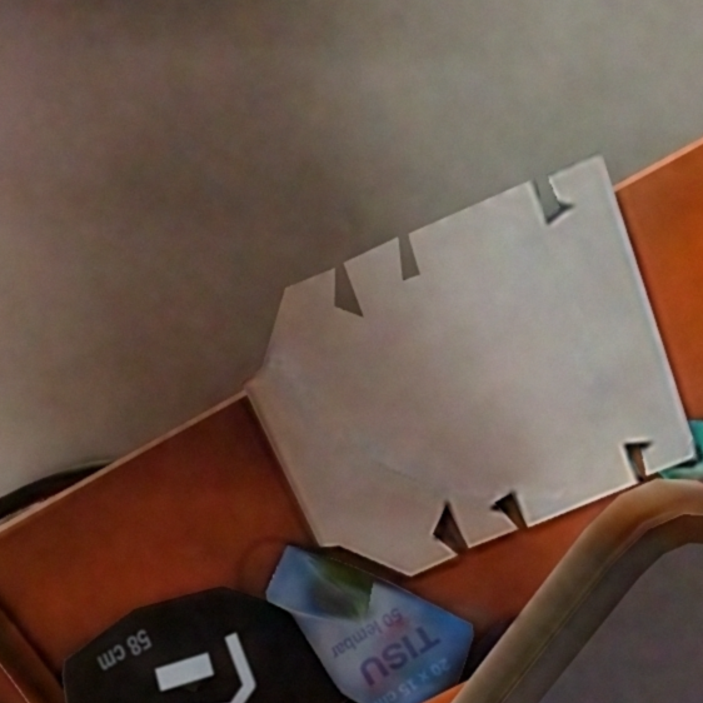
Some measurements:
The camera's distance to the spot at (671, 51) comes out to 0.933 m.
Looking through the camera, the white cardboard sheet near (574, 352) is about 0.814 m away.
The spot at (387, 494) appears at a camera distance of 0.831 m.
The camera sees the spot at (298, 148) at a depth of 0.943 m.
